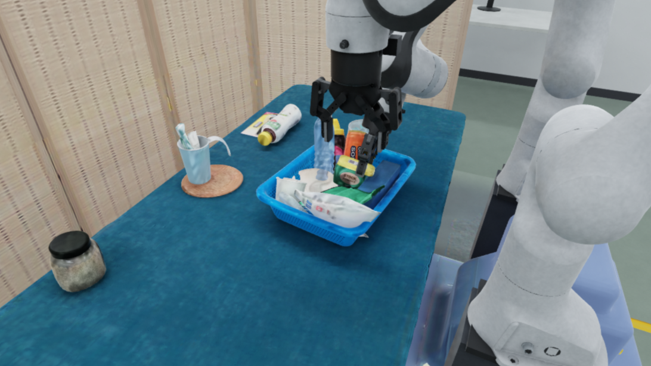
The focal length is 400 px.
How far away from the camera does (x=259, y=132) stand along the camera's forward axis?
1.30 meters

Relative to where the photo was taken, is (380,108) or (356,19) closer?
(356,19)

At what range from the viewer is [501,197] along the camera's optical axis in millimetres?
1048

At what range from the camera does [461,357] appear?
2.332ft

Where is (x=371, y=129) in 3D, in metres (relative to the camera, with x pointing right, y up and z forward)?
(0.108, 0.126, 0.946)

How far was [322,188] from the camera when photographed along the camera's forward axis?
1.05 m

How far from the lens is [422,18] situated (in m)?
0.42

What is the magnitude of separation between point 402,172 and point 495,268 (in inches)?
17.31

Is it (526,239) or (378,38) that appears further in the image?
(526,239)

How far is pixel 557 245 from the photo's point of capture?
55.6 cm

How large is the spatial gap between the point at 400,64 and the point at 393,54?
173 millimetres

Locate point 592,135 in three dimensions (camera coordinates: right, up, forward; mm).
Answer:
(307, 55, 463)

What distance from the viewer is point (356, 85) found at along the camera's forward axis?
1.882 ft

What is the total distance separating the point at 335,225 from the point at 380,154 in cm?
34.1

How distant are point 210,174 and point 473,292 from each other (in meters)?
0.70

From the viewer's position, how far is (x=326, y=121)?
65.7cm

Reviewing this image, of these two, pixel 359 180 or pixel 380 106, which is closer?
pixel 380 106

